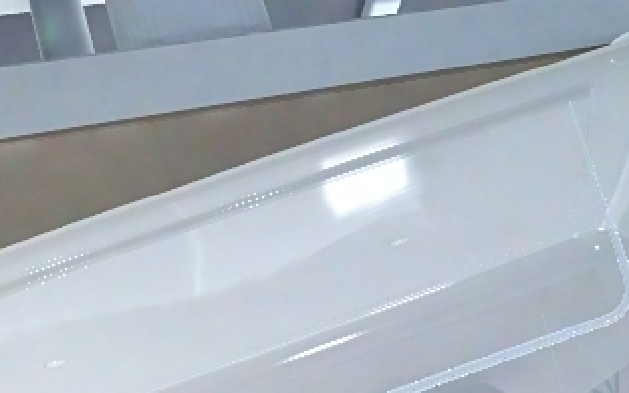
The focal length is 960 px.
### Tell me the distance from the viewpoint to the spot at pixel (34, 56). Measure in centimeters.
164.8

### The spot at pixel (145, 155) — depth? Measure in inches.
8.7

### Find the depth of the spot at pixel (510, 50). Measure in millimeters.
232

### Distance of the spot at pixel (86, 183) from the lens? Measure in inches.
8.8

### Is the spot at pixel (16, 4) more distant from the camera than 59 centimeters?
yes

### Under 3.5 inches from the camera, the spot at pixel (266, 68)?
no

